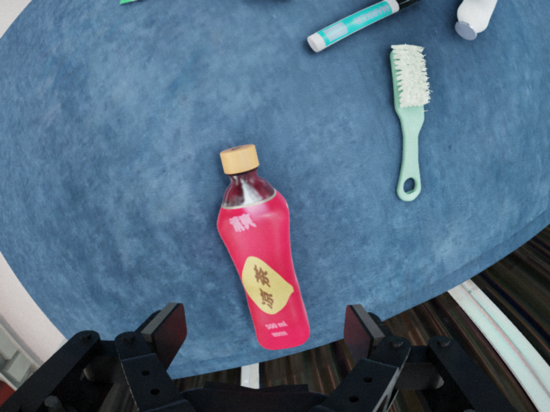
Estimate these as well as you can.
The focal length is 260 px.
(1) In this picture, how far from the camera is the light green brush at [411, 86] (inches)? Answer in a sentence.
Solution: The light green brush at [411, 86] appears at a camera distance of 7.7 inches.
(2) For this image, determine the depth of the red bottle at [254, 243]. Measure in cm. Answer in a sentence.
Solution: In camera coordinates, the red bottle at [254, 243] has a depth of 20.8 centimeters.
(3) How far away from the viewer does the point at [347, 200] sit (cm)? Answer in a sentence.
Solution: Relative to the camera, the point at [347, 200] sits at a depth of 26.2 centimeters.
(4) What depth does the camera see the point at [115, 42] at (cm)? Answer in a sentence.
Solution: The camera sees the point at [115, 42] at a depth of 18.9 centimeters.
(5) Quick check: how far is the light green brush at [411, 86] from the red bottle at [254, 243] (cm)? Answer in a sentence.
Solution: The direct distance between the light green brush at [411, 86] and the red bottle at [254, 243] works out to 20.1 centimeters.
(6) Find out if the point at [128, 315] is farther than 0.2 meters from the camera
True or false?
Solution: True.
